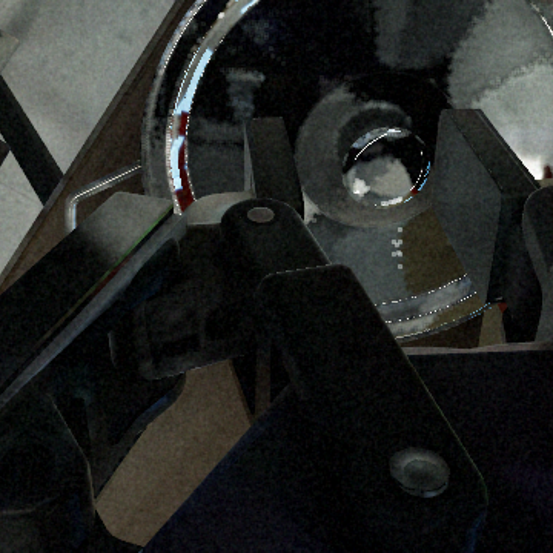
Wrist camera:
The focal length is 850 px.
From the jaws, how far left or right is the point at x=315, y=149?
My estimate is 0.007 meters left.

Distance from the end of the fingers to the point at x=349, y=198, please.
0.015 meters.

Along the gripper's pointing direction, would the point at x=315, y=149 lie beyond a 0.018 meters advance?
No.

